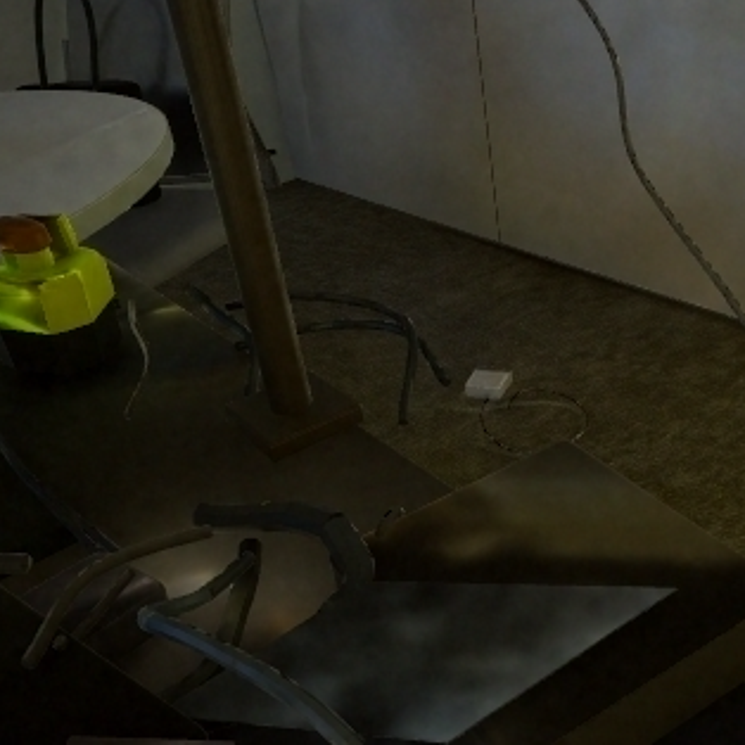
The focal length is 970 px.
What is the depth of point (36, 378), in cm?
61.9
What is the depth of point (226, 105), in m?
0.438
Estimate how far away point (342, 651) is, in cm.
32.8
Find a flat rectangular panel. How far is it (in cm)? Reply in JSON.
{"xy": [601, 535], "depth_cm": 36.7}
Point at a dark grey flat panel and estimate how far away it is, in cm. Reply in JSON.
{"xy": [433, 646], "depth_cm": 32.4}
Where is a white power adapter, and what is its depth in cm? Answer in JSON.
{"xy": [485, 380], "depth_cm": 203.0}
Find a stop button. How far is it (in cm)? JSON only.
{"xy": [20, 314], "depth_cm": 59.2}
